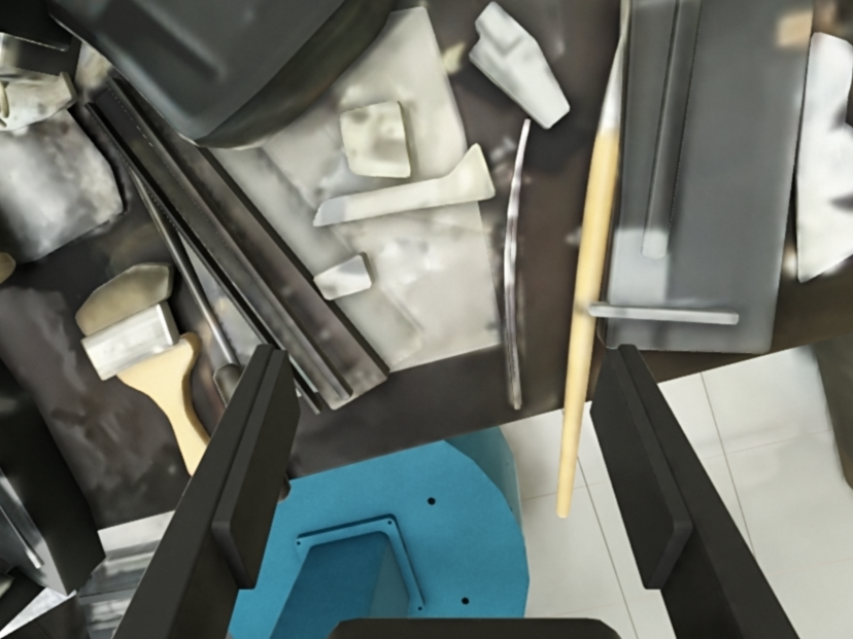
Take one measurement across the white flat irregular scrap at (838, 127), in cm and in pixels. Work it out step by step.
Physical span: about 12.4 cm
Endpoints: (838, 38), (838, 262)
Span in the image = 262 - 38 = 224 px
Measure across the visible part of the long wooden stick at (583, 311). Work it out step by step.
Physical span: about 29.5 cm
Endpoints: (556, 511), (621, 35)
Span in the image = sqrt((621 - 556)^2 + (511 - 35)^2) = 480 px
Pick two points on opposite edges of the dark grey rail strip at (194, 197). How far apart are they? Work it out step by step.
Physical span: about 24.5 cm
Endpoints: (105, 88), (359, 396)
Span in the image = sqrt((359 - 105)^2 + (396 - 88)^2) = 399 px
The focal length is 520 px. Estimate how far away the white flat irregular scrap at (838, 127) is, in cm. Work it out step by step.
Depth = focal length * physical span / span in the image = 520 * 12.4 / 224 = 28.8 cm
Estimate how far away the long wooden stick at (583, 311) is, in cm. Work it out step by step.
Depth = focal length * physical span / span in the image = 520 * 29.5 / 480 = 32.0 cm
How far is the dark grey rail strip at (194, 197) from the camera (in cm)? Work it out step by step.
Depth = focal length * physical span / span in the image = 520 * 24.5 / 399 = 31.9 cm
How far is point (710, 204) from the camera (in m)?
0.283
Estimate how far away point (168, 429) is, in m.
0.363
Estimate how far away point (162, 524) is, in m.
1.233
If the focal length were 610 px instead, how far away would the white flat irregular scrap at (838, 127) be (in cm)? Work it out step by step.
Depth = focal length * physical span / span in the image = 610 * 12.4 / 224 = 33.8 cm
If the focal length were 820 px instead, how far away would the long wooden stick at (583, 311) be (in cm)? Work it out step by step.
Depth = focal length * physical span / span in the image = 820 * 29.5 / 480 = 50.4 cm
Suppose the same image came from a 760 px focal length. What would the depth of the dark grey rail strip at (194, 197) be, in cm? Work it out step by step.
Depth = focal length * physical span / span in the image = 760 * 24.5 / 399 = 46.7 cm
